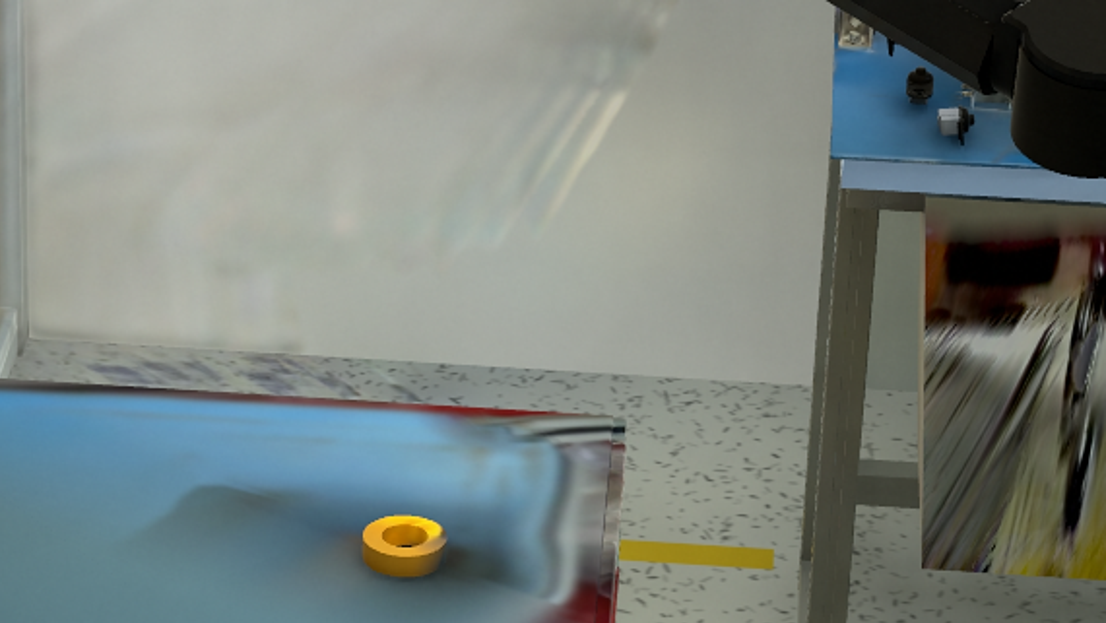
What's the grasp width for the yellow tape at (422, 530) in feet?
0.2ft

